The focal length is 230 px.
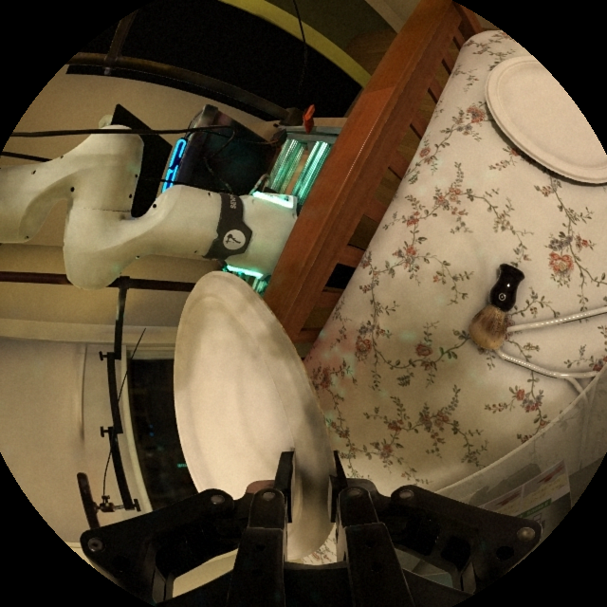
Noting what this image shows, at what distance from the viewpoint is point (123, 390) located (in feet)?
2.454

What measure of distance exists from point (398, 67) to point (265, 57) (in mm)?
1471

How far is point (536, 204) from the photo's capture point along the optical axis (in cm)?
17.1

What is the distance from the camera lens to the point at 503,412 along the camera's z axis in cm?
20.2

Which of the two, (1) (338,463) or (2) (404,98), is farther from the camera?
(2) (404,98)

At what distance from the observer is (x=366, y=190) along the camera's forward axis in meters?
0.343

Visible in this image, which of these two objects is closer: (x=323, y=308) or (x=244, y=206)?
(x=244, y=206)

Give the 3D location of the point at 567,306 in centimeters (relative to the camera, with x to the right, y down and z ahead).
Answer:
(32.0, 0.4, 14.9)

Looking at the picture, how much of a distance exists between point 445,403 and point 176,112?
1.785 meters

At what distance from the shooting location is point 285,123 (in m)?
0.469

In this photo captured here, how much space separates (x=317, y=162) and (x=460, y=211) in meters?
0.261

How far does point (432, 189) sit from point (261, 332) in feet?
1.131

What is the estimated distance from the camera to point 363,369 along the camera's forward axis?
37.2 cm

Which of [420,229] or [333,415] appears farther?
[333,415]

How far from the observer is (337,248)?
391 millimetres

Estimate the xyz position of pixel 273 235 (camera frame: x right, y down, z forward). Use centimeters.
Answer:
(-4.9, -11.2, 37.3)

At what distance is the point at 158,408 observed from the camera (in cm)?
83.3
